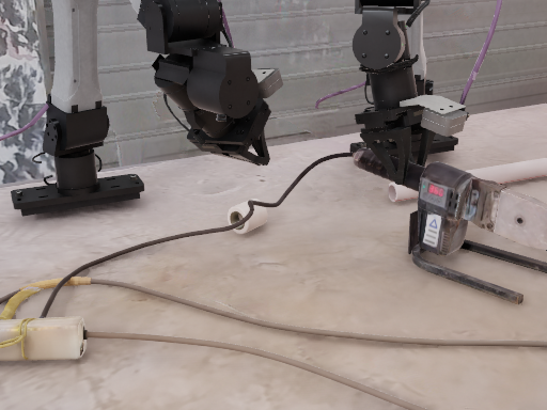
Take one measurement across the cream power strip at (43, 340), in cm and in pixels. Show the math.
Physical size ≈ 4.2 cm
Edge pixels: (43, 318), (44, 359)
Size in the image = sqrt((44 - 43)^2 + (359 - 318)^2) = 41 px
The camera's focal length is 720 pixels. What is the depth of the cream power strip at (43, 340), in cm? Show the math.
Distance from the camera = focal length * physical size / size in the image = 720 * 4.2 / 41 = 73.8 cm
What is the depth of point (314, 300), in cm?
84.8
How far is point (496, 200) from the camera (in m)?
0.860
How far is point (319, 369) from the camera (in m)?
0.675
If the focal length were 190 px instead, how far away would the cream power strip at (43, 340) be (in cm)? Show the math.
Distance from the camera = focal length * physical size / size in the image = 190 * 4.2 / 41 = 19.5 cm
